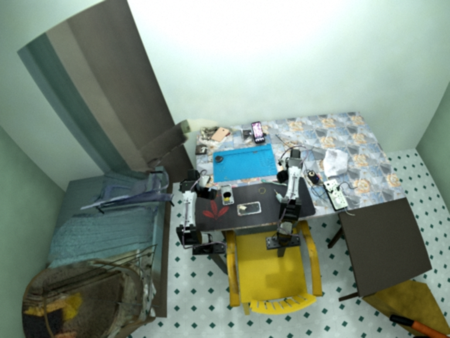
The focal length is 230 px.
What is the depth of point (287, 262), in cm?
151.0
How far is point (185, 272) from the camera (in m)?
1.989
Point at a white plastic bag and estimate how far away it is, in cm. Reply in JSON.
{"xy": [337, 157], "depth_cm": 153.8}
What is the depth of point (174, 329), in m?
1.662
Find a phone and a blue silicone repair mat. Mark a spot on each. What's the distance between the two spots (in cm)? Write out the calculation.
Phone: at (258, 130), depth ~ 176.6 cm
Blue silicone repair mat: at (242, 169), depth ~ 169.3 cm
Gap across the image ~ 32.8 cm
Depth gap = 176.6 - 169.3 = 7.3 cm
Straight-line distance = sqrt(gap across the image**2 + depth gap**2) = sqrt(32.8**2 + 7.3**2) = 33.6 cm
